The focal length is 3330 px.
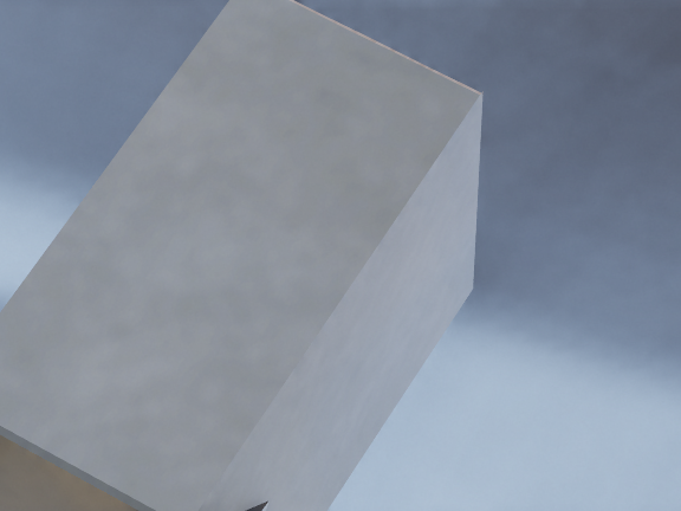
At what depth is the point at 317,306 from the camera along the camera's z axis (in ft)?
1.757

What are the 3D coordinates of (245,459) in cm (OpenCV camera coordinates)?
(-1.5, 3.2, 52.9)

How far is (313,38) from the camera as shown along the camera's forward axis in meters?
0.561

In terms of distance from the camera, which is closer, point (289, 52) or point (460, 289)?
point (289, 52)

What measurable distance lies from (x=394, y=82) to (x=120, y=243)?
0.178 feet

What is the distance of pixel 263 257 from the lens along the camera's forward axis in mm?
540

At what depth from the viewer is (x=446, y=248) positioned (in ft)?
1.913

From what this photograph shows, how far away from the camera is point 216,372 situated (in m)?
0.530

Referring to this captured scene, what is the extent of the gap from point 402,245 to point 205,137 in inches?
1.47

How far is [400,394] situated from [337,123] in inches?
2.72

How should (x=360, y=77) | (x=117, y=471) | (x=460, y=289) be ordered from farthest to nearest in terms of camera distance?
(x=460, y=289) → (x=360, y=77) → (x=117, y=471)

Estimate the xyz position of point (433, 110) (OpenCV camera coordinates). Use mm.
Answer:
(15, -24, 554)

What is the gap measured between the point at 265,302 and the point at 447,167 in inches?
1.70

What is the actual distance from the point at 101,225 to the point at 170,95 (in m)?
0.027

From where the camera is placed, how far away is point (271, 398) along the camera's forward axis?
52.8 centimetres

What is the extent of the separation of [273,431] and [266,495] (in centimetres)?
1.8

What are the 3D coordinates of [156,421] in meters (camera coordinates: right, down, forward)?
(-0.029, 0.026, 0.526)

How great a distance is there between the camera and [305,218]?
54.4 centimetres

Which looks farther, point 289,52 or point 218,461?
point 289,52

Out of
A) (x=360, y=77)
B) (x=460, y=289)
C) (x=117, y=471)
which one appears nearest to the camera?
(x=117, y=471)

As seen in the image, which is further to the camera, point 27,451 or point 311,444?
point 311,444

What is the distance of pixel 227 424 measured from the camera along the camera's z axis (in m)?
0.525

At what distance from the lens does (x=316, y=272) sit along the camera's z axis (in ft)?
1.767
